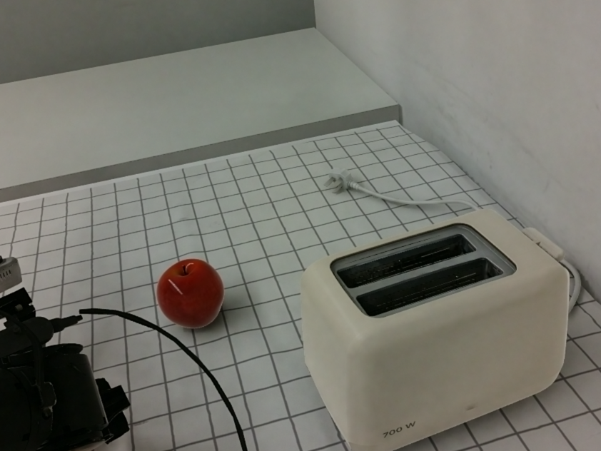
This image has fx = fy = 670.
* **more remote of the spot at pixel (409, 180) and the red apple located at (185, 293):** the spot at pixel (409, 180)
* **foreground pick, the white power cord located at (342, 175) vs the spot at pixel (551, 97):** the spot at pixel (551, 97)
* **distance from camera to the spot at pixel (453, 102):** 41.9 inches
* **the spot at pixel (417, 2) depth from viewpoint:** 43.7 inches
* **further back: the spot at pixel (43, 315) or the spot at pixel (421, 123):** the spot at pixel (421, 123)
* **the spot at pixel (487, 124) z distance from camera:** 38.2 inches
